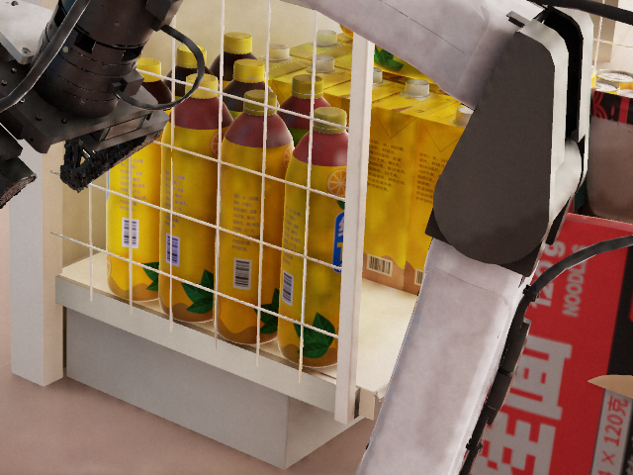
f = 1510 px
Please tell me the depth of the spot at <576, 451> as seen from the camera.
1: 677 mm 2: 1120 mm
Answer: 2
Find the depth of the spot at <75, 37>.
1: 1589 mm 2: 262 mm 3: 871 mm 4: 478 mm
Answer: 3
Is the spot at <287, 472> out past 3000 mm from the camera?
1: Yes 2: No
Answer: 2
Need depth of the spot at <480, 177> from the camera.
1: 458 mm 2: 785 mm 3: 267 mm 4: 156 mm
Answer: 2
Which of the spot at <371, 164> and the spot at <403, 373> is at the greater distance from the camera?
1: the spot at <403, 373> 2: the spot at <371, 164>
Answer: 2
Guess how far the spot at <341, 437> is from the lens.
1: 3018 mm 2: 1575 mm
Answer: 2
